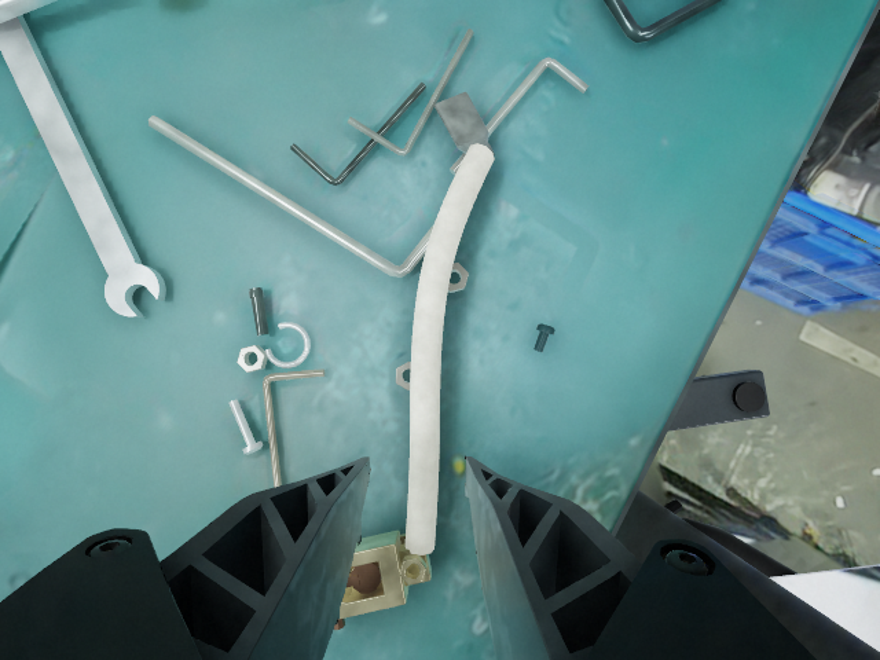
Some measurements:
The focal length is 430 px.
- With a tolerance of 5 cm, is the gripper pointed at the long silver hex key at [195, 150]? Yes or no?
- no
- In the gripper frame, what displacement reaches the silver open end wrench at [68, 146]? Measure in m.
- left 0.114 m, up 0.098 m and forward 0.038 m
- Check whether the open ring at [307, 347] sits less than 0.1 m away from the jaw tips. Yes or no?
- yes
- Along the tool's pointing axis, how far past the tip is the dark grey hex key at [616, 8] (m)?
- 0.048 m
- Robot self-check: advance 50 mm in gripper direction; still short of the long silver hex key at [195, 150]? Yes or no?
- no
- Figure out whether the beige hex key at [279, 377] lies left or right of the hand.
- left
